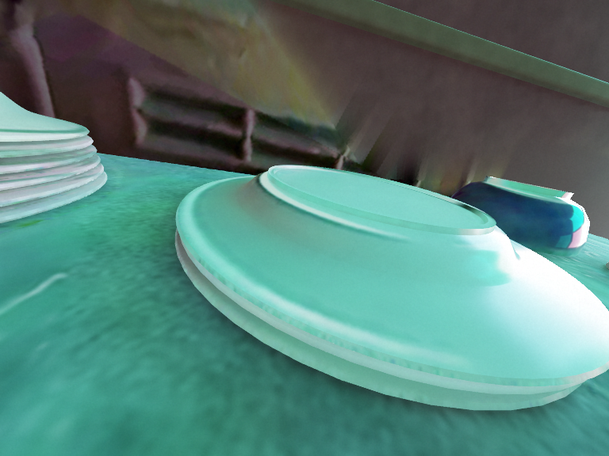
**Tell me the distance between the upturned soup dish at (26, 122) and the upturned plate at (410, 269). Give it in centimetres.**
22.4 cm.

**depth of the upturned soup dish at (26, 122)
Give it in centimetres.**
12.8 cm.

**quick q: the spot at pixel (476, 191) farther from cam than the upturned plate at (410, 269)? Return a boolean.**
True

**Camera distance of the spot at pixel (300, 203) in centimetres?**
10.1 cm.

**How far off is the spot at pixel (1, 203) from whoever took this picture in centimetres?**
9.8 cm.

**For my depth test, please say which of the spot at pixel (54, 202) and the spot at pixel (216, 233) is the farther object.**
The spot at pixel (54, 202).

